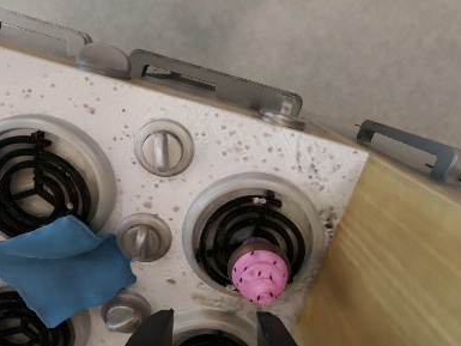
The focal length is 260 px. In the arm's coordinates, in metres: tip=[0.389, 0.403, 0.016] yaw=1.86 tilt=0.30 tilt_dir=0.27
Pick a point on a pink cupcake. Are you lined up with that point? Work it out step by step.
Pink cupcake: at (264, 268)
Spot straight below the gripper: (220, 239)
Offset right in the picture ≈ 0.035 m
Offset up in the picture ≈ 0.005 m, after correcting for the viewing angle (in raw pixels, the point is below the landing spot)
Picture right, in the arm's axes = (cos(yaw), sin(yaw)) = (cos(1.86), sin(1.86)) = (-0.285, 0.958)
Picture up, in the arm's axes = (-sin(yaw), cos(yaw)) = (-0.958, -0.285)
Move = offset right · picture right + offset up · picture up = 0.035 · (-0.285, 0.958) + 0.005 · (-0.958, -0.285) = (-0.015, 0.032) m
Goal = tip + move = (0.389, 0.403) + (-0.015, 0.032) = (0.374, 0.435) m
Distance to move = √((-0.015)² + 0.032²) = 0.035 m
Lined up (within 0.02 m)? 0.035 ≥ 0.02, so no
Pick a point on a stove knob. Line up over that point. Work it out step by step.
Stove knob: at (139, 242)
Spot straight below the gripper: (220, 239)
Offset right in the picture ≈ -0.074 m
Offset up in the picture ≈ -0.003 m
Picture right, in the arm's axes = (cos(yaw), sin(yaw)) = (cos(1.86), sin(1.86)) = (-0.285, 0.958)
Picture up, in the arm's axes = (-sin(yaw), cos(yaw)) = (-0.958, -0.285)
Move = offset right · picture right + offset up · picture up = -0.074 · (-0.285, 0.958) + (-0.003) · (-0.958, -0.285) = (0.024, -0.070) m
Goal = tip + move = (0.389, 0.403) + (0.024, -0.070) = (0.413, 0.333) m
Distance to move = √(0.024² + (-0.070)²) = 0.074 m
Lined up to begin with (within 0.02 m)? 0.074 ≥ 0.02, so no
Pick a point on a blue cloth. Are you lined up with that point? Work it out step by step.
Blue cloth: at (49, 256)
Spot straight below the gripper: (220, 239)
Offset right in the picture ≈ -0.152 m
Offset up in the picture ≈ -0.011 m
Picture right, in the arm's axes = (cos(yaw), sin(yaw)) = (cos(1.86), sin(1.86)) = (-0.285, 0.958)
Picture up, in the arm's axes = (-sin(yaw), cos(yaw)) = (-0.958, -0.285)
Move = offset right · picture right + offset up · picture up = -0.152 · (-0.285, 0.958) + (-0.011) · (-0.958, -0.285) = (0.054, -0.142) m
Goal = tip + move = (0.389, 0.403) + (0.054, -0.142) = (0.443, 0.261) m
Distance to move = √(0.054² + (-0.142)²) = 0.152 m
Lined up (within 0.02 m)? 0.152 ≥ 0.02, so no
